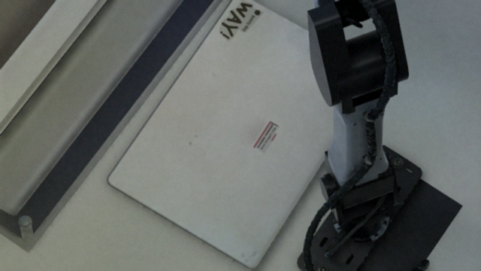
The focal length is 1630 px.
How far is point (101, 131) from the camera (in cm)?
225.1
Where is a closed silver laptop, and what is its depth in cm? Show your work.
Location: (196, 161)
Edges: (178, 227), (304, 28)
Apparent size = sqrt((304 - 178)^2 + (227 - 28)^2) = 236 px
Actual size ≈ 32.1 cm
Distance from the camera = focal length * actual size / apparent size = 1630 * 32.1 / 236 = 221.7 cm
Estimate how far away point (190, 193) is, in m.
2.100
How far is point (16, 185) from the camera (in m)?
2.082
